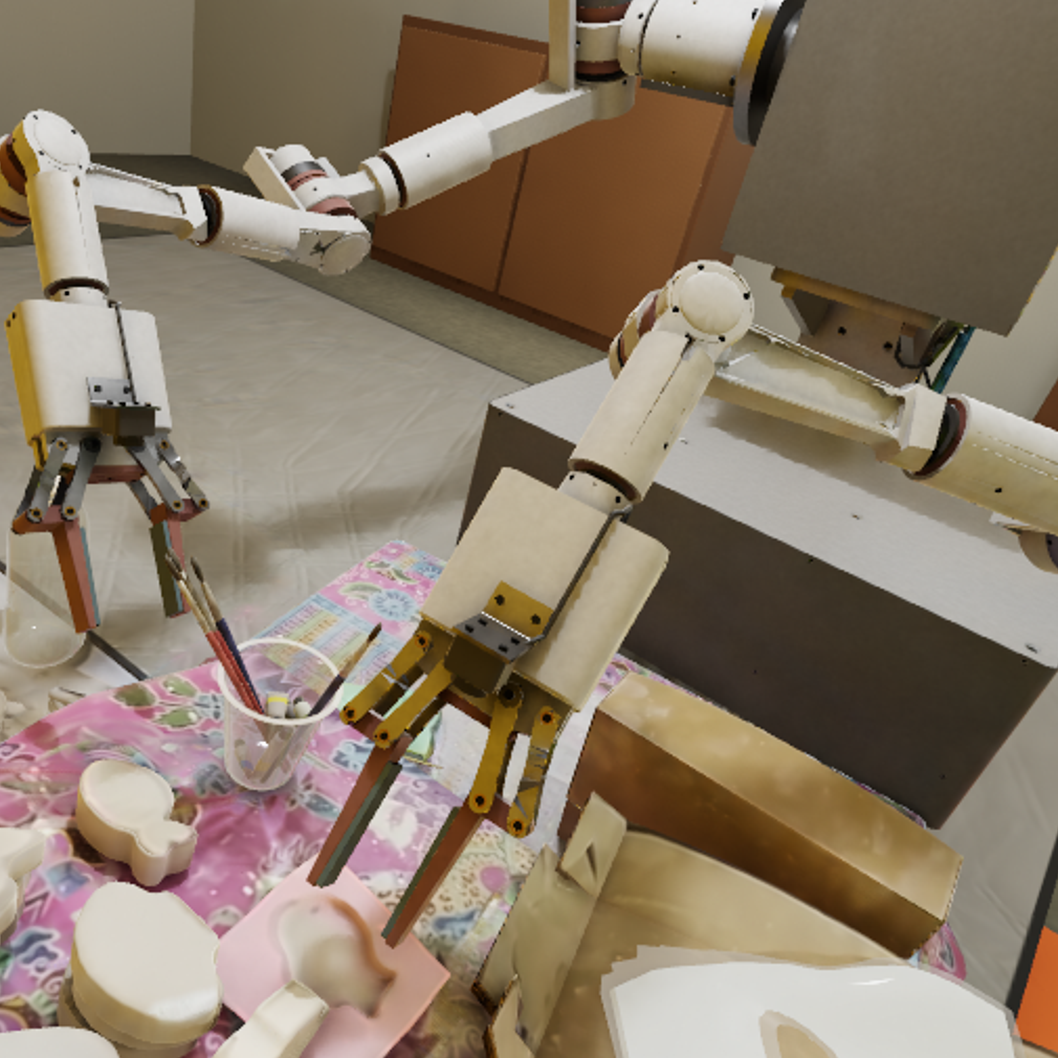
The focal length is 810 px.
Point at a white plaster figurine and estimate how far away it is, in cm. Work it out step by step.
Position in the image: (143, 943)
Endpoints: (71, 949), (217, 978)
Span in pixels = sqrt((217 - 71)^2 + (978 - 949)^2) = 149 px
Actual span: about 6.0 cm
Depth = focal length * actual span / span in pixels = 810 * 6.0 / 149 = 32.6 cm
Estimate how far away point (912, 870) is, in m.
0.471
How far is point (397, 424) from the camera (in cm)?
169.0
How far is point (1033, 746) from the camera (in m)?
1.144
